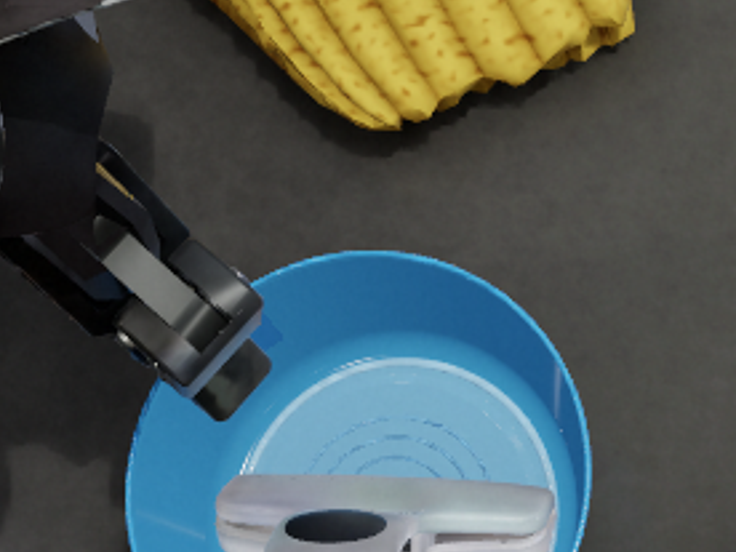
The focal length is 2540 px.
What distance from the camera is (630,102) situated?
27.99 inches

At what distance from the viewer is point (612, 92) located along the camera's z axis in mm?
713

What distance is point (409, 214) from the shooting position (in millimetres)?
715

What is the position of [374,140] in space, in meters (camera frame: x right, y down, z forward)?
(0.002, -0.039, 0.726)

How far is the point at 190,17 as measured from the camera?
29.68 inches

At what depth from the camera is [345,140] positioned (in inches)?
28.66

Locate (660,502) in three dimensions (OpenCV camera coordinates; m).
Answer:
(0.077, 0.060, 0.670)

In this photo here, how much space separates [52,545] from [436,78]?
0.551 ft

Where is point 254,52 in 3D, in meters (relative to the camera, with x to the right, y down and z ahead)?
(-0.033, -0.066, 0.745)

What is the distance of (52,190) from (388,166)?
191 mm

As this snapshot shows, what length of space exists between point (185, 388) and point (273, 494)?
96 millimetres

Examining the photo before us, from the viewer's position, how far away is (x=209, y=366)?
0.570 m

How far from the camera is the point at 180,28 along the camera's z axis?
75.4cm

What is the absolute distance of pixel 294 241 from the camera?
2.364 feet

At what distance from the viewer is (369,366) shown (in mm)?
685
